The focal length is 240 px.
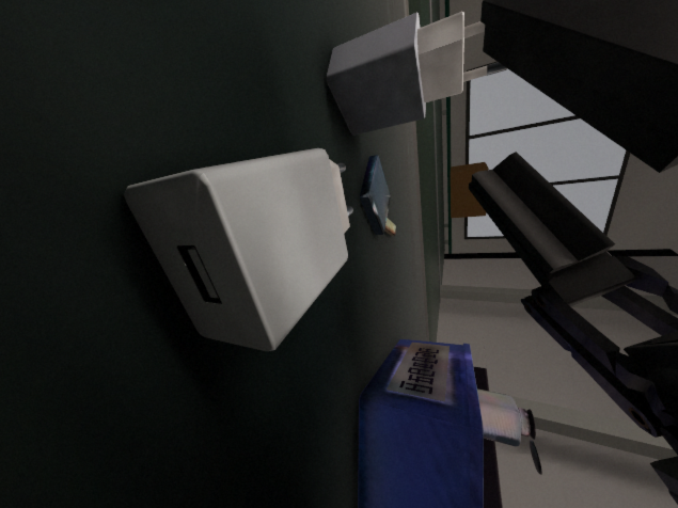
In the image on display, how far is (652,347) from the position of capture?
0.211ft

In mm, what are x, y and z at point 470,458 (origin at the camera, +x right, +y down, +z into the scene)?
(67, 106, 125)

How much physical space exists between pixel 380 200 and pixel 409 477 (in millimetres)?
176

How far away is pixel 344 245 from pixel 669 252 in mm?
1817

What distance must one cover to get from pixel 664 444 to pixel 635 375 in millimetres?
690

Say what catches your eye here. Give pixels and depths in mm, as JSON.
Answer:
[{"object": "white charger", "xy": [364, 82], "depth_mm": 116}, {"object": "small blue bin", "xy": [399, 423], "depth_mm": 144}]

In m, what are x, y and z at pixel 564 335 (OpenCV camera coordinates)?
(0.091, 0.033, 0.099)

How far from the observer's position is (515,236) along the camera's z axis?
0.357ft

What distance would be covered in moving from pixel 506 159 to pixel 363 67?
0.080 m

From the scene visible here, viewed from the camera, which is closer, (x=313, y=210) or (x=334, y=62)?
(x=313, y=210)

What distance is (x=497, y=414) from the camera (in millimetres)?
409

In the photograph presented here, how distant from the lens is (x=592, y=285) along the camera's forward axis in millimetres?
92

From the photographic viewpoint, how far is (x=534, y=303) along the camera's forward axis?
114mm

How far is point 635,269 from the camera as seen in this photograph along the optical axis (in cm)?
8.9

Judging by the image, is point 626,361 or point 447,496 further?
point 447,496

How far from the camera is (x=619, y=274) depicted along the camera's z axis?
0.296ft

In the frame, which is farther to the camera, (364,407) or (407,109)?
(364,407)

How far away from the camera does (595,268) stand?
0.094 m
